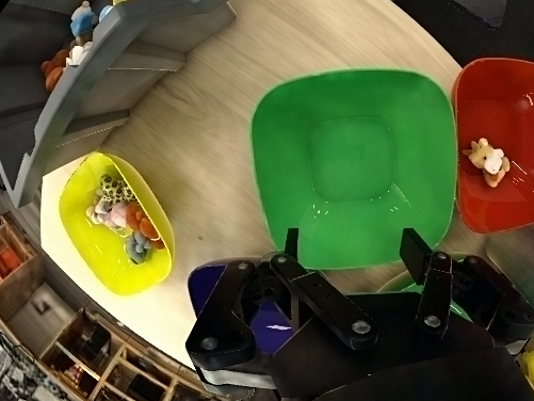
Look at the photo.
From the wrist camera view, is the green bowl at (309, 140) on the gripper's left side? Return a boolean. True
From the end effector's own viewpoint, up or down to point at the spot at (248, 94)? The gripper should go up.
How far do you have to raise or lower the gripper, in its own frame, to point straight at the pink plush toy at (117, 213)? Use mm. Move 32 mm down.
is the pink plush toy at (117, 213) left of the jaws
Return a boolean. True
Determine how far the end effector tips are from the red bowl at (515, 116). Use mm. approx 316 mm
